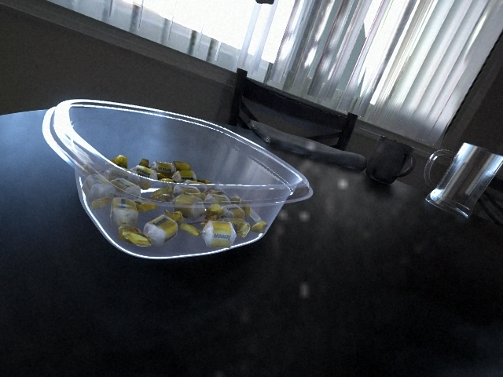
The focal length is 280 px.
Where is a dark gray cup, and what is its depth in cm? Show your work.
Position in the image: (394, 159)
Edges: (371, 154), (412, 171)
Apparent span = √((412 - 371)² + (171 - 154)²) = 44 px
Actual span ≈ 10.6 cm
Depth = focal length × actual span / apparent span = 280 × 10.6 / 44 = 67.5 cm
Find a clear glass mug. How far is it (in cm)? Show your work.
Position in the image: (449, 192)
Edges: (442, 209), (474, 145)
Apparent span = √((474 - 442)² + (209 - 145)²) = 72 px
Actual span ≈ 15.6 cm
Depth = focal length × actual span / apparent span = 280 × 15.6 / 72 = 60.7 cm
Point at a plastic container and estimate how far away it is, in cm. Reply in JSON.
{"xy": [124, 214], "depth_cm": 14.4}
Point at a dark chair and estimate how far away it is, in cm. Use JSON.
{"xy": [267, 97], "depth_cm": 89.1}
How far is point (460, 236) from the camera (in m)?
0.485
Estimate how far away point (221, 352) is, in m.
0.126
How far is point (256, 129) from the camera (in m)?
0.727
